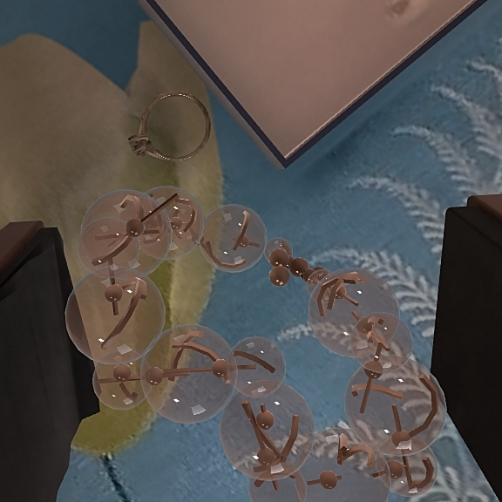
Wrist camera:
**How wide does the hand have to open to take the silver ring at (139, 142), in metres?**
0.020 metres

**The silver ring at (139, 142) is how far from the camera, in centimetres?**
16.6 centimetres

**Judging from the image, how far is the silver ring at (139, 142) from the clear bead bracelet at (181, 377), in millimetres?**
113 millimetres

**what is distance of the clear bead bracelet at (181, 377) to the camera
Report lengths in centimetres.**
6.4 centimetres

